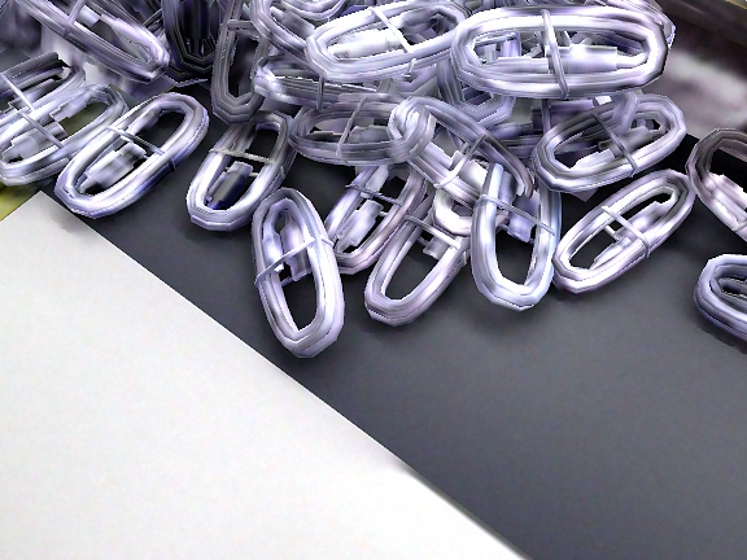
- What is the maximum extent of the loose white cable @ (75, 197)? Tell me briefly.
- Best guess, 7.4 centimetres.
- Depth of the loose white cable @ (75, 197) from the viewer? Tell me briefly.
- Looks like 44.9 centimetres.
